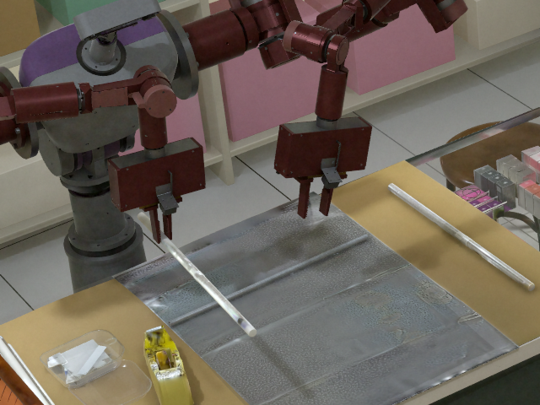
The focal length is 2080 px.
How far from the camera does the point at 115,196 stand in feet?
11.733

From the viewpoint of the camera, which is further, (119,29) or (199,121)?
(199,121)

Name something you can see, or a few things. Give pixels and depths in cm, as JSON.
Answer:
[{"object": "long white tube", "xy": [191, 267], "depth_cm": 355.5}, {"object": "yellow tape dispenser", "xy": [176, 383], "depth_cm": 346.8}]

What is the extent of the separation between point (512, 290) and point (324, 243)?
15.15 inches

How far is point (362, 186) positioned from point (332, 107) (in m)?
0.500

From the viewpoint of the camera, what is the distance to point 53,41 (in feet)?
12.427

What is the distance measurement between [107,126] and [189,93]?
17.2 centimetres

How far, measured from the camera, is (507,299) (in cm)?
364.5

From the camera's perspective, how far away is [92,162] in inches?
158.78

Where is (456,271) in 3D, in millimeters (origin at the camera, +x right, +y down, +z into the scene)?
(333, 123, 3735)

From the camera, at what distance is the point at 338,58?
3500 mm

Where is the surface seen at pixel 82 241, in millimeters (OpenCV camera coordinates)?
(-373, 78, 4141)

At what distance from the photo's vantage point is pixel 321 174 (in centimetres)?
358.2

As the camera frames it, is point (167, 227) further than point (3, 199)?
No

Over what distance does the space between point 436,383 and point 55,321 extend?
0.725m

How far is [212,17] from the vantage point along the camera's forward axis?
3.956 metres

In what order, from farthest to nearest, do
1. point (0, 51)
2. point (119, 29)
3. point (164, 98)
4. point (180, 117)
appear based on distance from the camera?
point (180, 117) > point (0, 51) > point (119, 29) > point (164, 98)

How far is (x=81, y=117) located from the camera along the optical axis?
3780 mm
